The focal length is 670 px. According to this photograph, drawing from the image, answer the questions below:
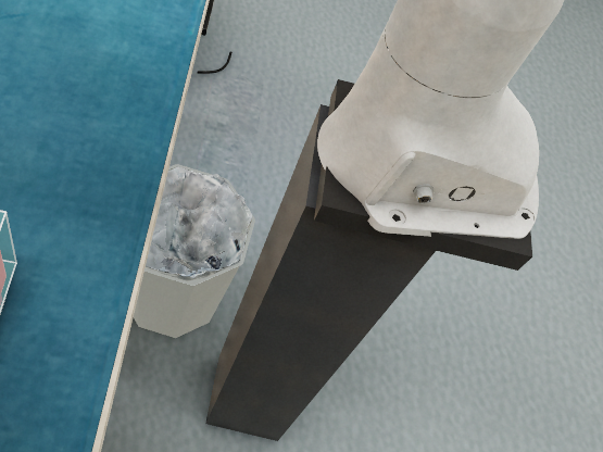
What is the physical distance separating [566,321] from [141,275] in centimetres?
125.4

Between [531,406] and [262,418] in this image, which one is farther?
[531,406]

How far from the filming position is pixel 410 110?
57.3 cm

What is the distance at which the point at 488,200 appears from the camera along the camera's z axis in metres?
0.65

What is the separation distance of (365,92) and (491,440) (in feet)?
3.26

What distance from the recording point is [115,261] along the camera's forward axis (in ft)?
1.88

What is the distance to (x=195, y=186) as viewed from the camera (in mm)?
1225

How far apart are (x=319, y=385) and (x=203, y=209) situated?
16.06 inches

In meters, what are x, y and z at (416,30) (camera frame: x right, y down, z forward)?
(0.084, -0.146, 0.529)

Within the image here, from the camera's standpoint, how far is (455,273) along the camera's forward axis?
1.58m

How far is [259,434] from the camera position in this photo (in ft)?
4.05

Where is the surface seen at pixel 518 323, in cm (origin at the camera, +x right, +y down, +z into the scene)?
(47.0, 21.5, 155.0)

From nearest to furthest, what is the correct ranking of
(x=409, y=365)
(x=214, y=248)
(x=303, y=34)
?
(x=214, y=248), (x=409, y=365), (x=303, y=34)

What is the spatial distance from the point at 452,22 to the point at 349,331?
17.90 inches

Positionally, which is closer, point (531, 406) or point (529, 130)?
point (529, 130)

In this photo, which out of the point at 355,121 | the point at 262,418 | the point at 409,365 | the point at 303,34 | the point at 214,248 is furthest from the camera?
the point at 303,34

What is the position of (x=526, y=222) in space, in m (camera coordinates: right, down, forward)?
(0.213, -0.003, 0.683)

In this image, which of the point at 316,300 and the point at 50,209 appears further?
the point at 316,300

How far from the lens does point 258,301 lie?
86.8cm

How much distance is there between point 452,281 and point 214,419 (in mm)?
651

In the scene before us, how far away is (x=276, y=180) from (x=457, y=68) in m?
1.08

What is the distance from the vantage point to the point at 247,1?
6.345 ft

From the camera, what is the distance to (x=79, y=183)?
1.989 feet
